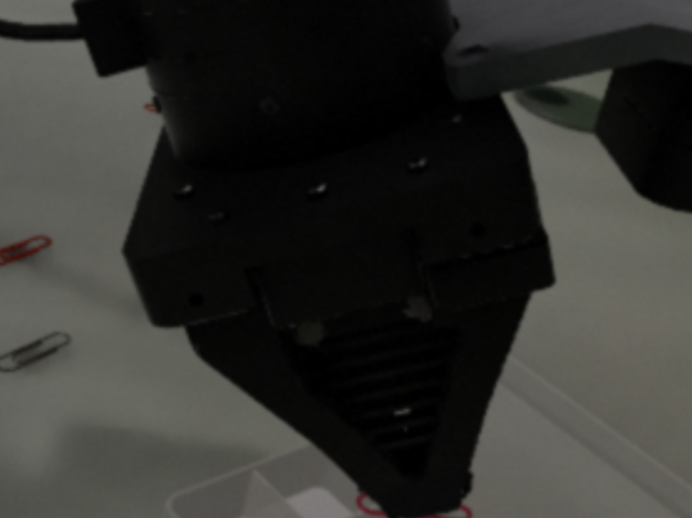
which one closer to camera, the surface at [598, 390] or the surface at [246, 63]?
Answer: The surface at [246, 63]
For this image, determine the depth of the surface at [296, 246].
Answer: 0.168 m
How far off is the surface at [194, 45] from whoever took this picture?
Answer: 0.180 m
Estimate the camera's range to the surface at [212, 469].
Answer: 0.296 m
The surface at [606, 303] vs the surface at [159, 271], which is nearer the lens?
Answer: The surface at [159, 271]
